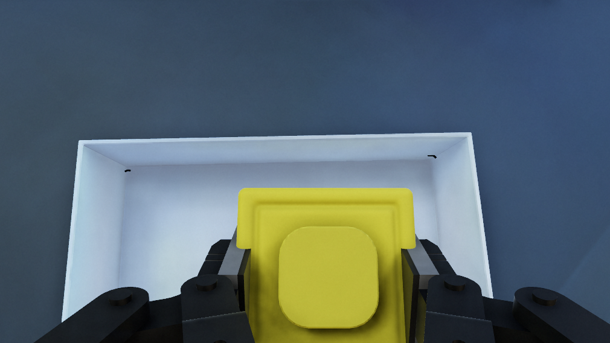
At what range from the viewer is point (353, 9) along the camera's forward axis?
24.2 centimetres

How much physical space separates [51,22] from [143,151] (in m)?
0.10

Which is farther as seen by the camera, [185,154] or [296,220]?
[185,154]

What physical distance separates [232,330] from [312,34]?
0.601ft

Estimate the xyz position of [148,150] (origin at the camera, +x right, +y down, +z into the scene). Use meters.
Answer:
(-0.062, -0.008, 0.183)

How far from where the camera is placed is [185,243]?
0.21 metres

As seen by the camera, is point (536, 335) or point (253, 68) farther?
point (253, 68)

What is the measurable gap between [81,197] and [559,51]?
0.771ft

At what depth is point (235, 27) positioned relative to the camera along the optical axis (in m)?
0.24

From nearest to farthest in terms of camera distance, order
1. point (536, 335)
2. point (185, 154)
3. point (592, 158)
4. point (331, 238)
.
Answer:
1. point (536, 335)
2. point (331, 238)
3. point (185, 154)
4. point (592, 158)

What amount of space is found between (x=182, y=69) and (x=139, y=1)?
45 millimetres

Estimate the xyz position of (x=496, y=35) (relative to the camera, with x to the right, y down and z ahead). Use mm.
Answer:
(99, -71, 241)

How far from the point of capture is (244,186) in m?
0.21

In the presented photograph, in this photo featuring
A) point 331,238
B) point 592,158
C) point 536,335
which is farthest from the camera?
point 592,158

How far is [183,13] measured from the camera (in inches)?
9.37

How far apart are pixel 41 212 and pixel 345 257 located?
15.6 centimetres

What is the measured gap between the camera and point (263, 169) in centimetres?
21.7

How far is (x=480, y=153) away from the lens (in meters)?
0.22

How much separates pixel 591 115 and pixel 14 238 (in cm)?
27.9

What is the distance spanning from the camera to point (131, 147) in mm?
177

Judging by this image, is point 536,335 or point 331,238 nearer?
point 536,335

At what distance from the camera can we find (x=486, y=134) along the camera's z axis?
227 mm

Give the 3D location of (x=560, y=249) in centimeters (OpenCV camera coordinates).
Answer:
(11.7, 3.6, 21.4)
